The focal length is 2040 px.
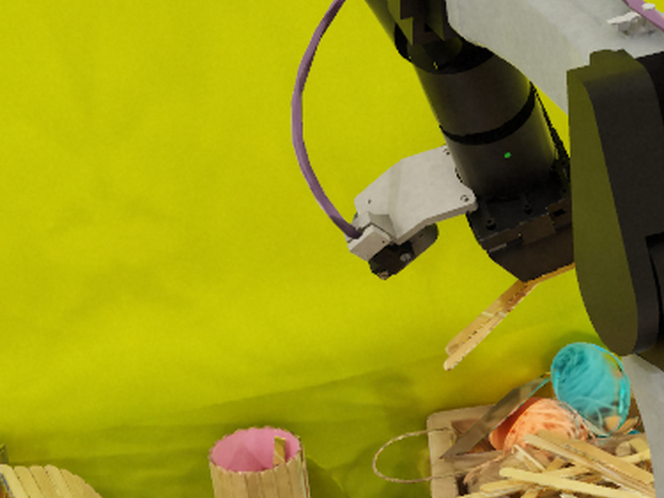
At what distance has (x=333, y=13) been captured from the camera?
1.19 meters

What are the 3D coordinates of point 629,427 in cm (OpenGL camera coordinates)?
(19.6, -11.8, -134.6)

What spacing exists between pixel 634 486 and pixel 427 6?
374 millimetres

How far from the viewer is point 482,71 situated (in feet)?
3.56

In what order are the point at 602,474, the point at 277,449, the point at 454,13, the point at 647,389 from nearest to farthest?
the point at 647,389, the point at 454,13, the point at 602,474, the point at 277,449

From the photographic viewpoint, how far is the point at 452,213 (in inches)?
45.66

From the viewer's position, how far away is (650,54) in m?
0.88

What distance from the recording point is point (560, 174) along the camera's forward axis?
1154 mm

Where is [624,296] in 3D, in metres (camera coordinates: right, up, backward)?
(0.124, -0.020, -0.864)

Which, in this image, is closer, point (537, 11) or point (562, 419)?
point (537, 11)

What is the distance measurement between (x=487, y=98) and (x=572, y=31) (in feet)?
0.62

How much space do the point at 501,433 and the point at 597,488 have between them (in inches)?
4.01

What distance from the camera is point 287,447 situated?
1389 mm

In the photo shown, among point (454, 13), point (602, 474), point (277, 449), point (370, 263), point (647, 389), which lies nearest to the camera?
point (647, 389)

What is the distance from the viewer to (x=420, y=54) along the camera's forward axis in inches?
43.39

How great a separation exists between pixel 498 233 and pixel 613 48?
0.889ft

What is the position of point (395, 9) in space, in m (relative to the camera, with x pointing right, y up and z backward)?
(0.033, 0.124, -1.063)

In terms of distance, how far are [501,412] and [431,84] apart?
0.33 metres

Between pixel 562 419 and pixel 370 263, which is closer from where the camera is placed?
pixel 370 263

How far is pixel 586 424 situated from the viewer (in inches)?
52.88

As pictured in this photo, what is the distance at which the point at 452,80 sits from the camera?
3.570 feet

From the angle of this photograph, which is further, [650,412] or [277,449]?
[277,449]

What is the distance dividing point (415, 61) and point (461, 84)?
0.03m
